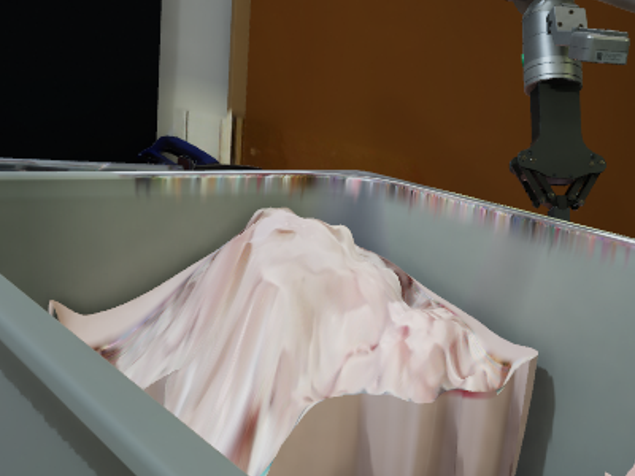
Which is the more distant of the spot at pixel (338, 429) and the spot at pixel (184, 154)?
The spot at pixel (184, 154).
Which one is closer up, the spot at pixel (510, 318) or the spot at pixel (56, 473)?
The spot at pixel (56, 473).
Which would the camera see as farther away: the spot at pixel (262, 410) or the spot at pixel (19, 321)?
The spot at pixel (262, 410).
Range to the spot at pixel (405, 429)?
About 49.2 cm.
